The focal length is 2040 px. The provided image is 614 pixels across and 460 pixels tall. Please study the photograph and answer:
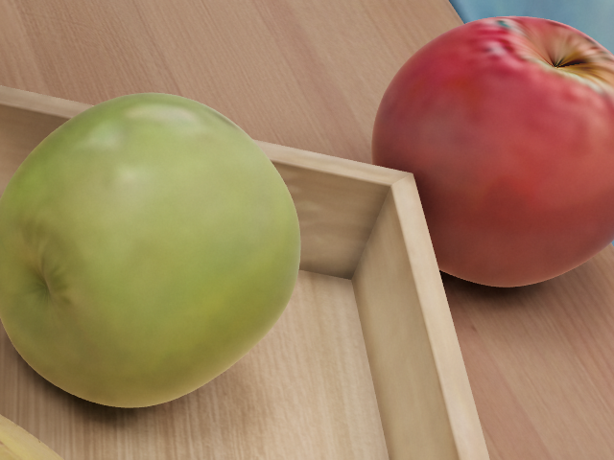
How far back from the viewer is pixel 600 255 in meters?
0.633

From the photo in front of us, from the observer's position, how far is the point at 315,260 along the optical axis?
56.6 cm

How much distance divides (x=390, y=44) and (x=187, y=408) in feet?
0.765

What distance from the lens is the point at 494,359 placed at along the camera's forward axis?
0.569 m

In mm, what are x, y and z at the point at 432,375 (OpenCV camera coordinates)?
(30, 35, 495)

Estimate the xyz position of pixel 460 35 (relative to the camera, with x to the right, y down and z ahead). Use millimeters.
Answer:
(43, -54, 572)

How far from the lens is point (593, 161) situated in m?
0.555

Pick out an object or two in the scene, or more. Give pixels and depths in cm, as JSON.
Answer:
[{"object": "red apple", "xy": [485, 135], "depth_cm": 55.1}]

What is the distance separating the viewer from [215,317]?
46.0cm

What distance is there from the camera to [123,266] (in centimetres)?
44.9

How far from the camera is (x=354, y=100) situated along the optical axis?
2.172 feet

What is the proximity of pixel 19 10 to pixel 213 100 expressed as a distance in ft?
0.223

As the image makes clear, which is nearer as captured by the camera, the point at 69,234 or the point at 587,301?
the point at 69,234

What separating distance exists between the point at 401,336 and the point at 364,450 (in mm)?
31

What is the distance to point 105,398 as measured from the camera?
0.472 m

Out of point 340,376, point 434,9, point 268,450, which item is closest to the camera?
point 268,450

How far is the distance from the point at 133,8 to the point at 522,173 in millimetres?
171

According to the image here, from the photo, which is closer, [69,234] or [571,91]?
[69,234]
